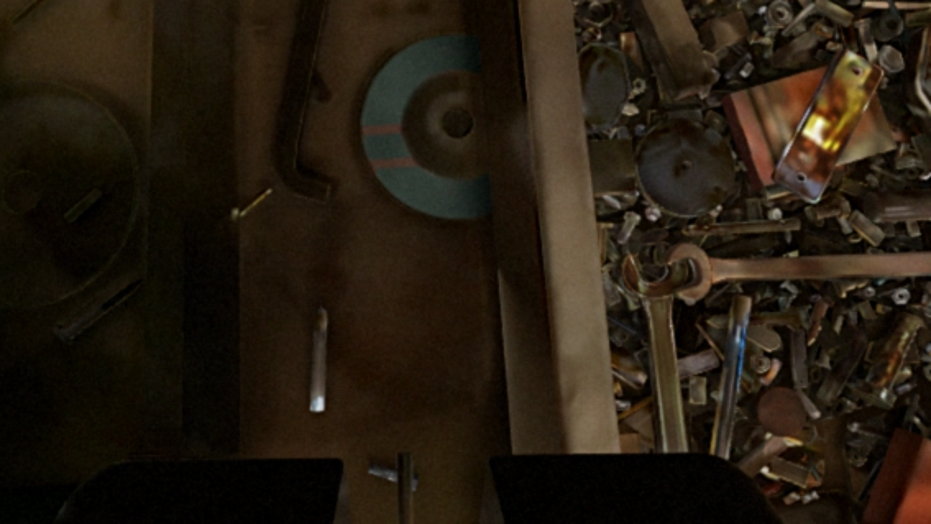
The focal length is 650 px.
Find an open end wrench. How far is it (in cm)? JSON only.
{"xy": [657, 307], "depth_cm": 28.4}
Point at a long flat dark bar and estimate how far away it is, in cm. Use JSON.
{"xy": [184, 79], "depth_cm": 34.1}
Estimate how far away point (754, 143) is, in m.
0.28
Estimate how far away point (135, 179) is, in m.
0.33
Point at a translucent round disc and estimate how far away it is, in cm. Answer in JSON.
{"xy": [2, 128], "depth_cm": 33.3}
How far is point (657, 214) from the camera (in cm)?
30.2
